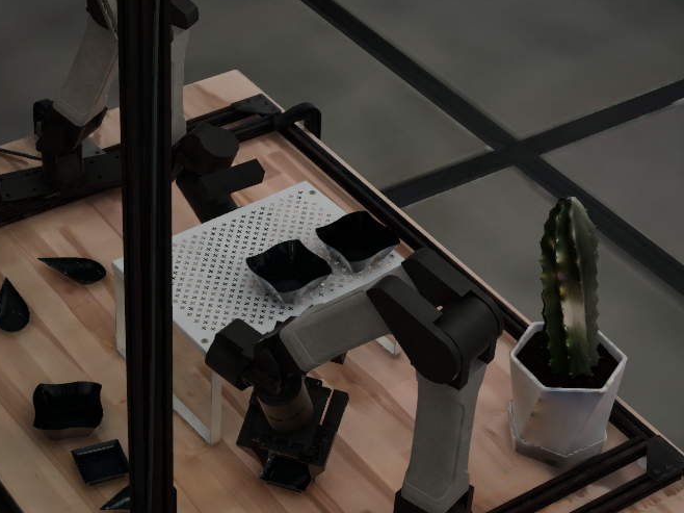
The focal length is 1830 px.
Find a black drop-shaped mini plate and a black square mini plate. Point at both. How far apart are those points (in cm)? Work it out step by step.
Black drop-shaped mini plate: pixel (79, 272), depth ≈ 259.6 cm
Black square mini plate: pixel (107, 464), depth ≈ 228.7 cm
Difference in the image plane ≈ 24.1 cm
Depth difference = 259.6 - 228.7 = 30.9 cm
Straight-line distance = √(difference in the image plane² + depth difference²) = √(24.1² + 30.9²) = 39.2 cm
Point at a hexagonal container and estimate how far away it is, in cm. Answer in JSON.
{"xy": [524, 447], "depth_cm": 231.3}
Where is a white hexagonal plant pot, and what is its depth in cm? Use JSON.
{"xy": [551, 380], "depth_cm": 224.4}
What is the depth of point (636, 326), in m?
3.847
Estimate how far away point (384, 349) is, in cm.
248.4
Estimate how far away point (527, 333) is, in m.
2.302
